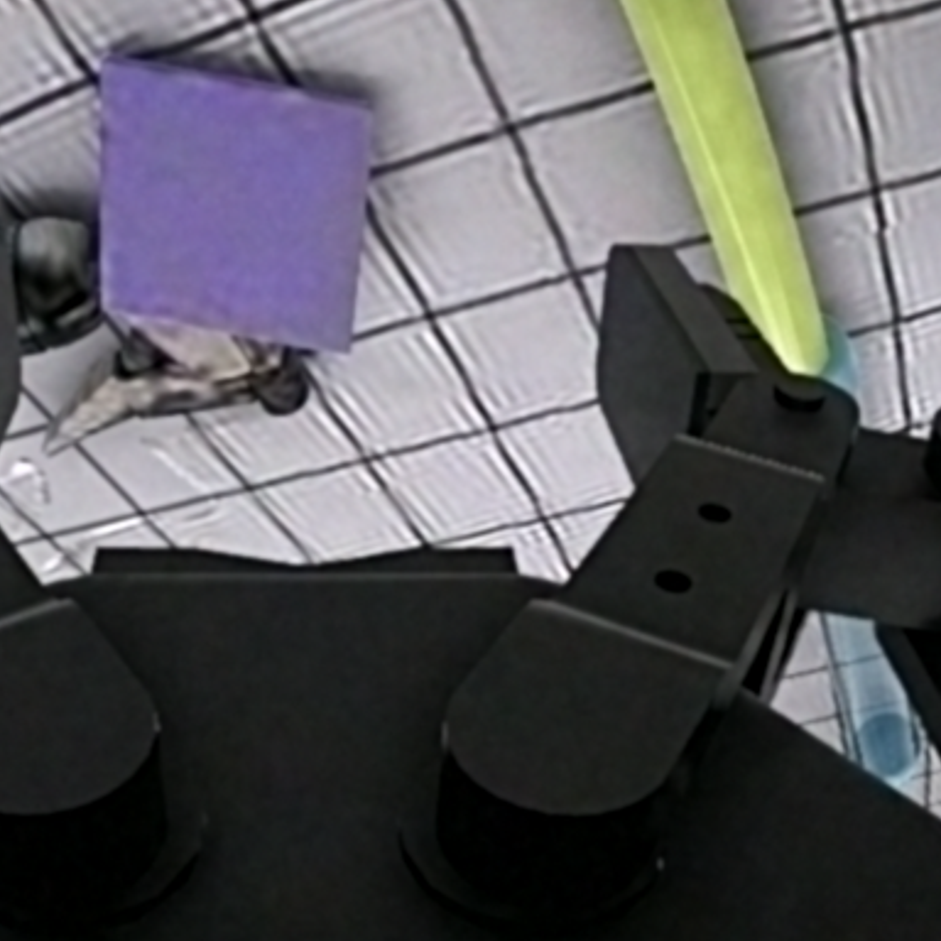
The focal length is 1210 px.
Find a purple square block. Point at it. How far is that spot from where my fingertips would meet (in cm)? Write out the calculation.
Where the fingertips would meet: at (307, 307), depth: about 15.1 cm
Purple square block: at (265, 160), depth: about 25.1 cm
Ahead = object depth - fingertip depth = 25.1 - 15.1 = 10.0 cm
Right of the fingertips: about -0.9 cm
Down from the fingertips: about -3.6 cm
Straight-line distance = sqrt(ahead^2 + right^2 + down^2) = sqrt(10.0^2 + (-0.9)^2 + (-3.6)^2) = 10.7 cm
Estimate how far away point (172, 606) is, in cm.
8.1
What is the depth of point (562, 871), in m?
0.055
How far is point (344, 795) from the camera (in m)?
0.065
